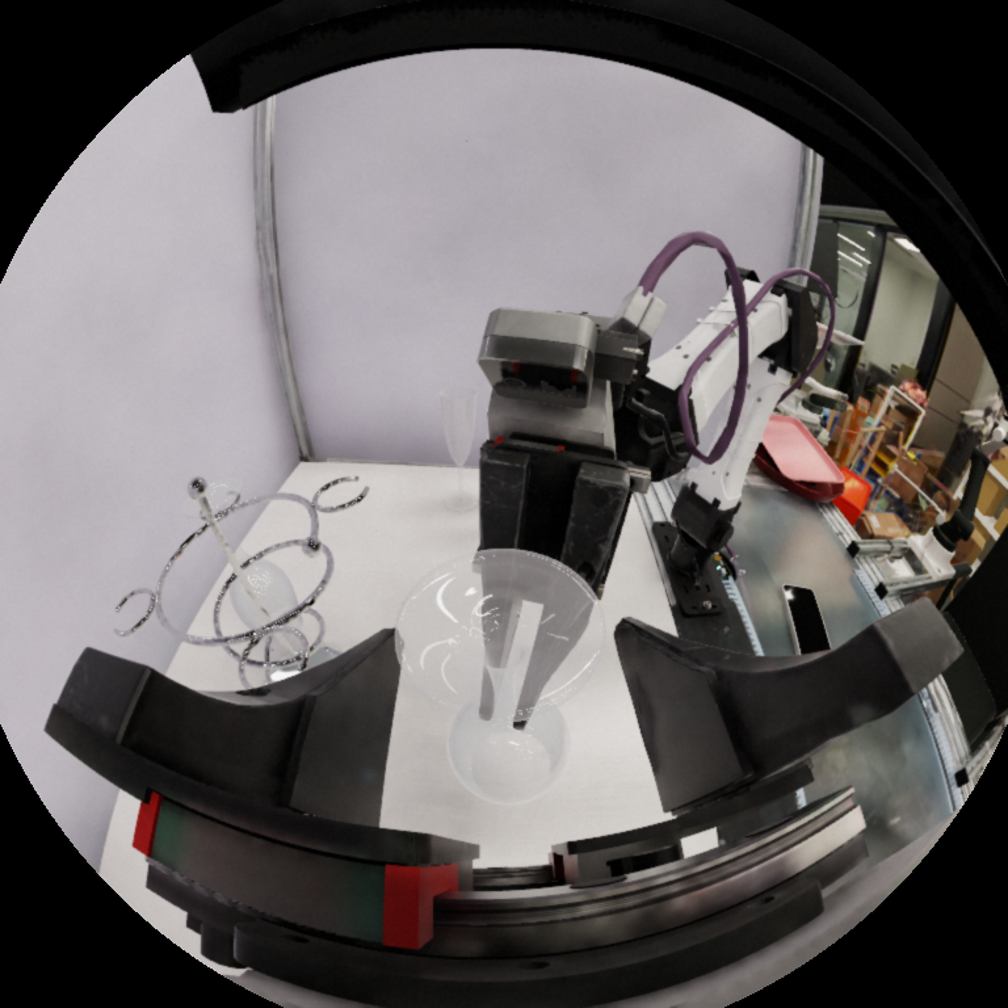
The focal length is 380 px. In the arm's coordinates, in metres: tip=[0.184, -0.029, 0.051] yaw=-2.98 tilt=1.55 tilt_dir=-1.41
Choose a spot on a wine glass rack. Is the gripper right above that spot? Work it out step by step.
Wine glass rack: at (196, 488)
Where the gripper would land: (503, 629)
Offset right in the picture: about -0.180 m
Offset up in the picture: about 0.072 m
Picture right, in the arm's axes = (cos(yaw), sin(yaw)) = (cos(-2.98), sin(-2.98)) = (-0.987, -0.161)
Picture up, in the arm's axes = (-sin(yaw), cos(yaw)) = (0.161, -0.987)
Move = offset right * picture right + offset up * picture up = -0.180 * (-0.987, -0.161) + 0.072 * (0.161, -0.987) = (0.189, -0.042) m
Goal = tip + move = (0.184, -0.029) + (0.189, -0.042) = (0.373, -0.071) m
Distance to move = sqrt(0.189^2 + (-0.042)^2) = 0.194 m
Lined up (within 0.02 m)? 0.194 >= 0.02, so no
